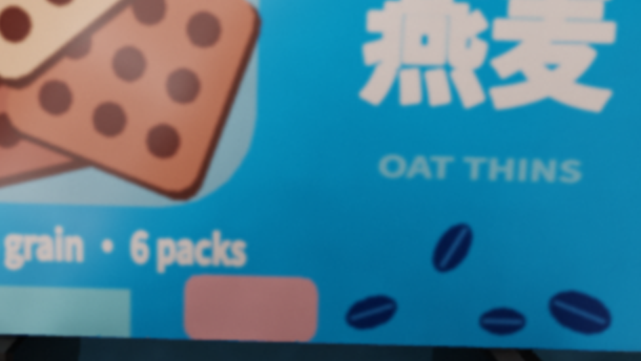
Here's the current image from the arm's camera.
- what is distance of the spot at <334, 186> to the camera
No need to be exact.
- about 4 in
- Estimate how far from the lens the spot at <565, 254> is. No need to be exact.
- about 5 in
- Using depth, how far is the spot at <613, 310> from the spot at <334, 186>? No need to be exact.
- about 2 in
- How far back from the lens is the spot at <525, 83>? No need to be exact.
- about 4 in
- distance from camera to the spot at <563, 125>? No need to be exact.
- about 4 in
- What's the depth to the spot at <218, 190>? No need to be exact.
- about 4 in
